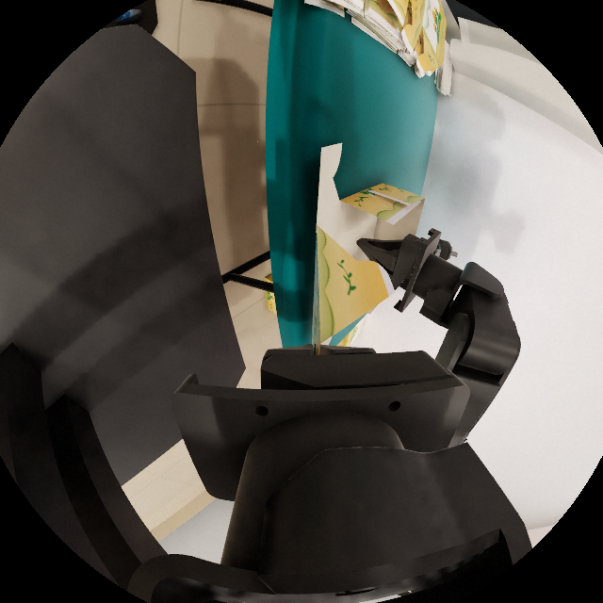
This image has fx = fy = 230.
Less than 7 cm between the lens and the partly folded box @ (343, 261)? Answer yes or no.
No.
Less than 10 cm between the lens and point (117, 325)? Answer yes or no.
No.
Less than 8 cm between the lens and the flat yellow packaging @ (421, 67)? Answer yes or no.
No.
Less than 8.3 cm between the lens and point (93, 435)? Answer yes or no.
No.
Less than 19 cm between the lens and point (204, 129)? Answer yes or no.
No.
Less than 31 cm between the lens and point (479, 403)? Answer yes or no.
Yes.
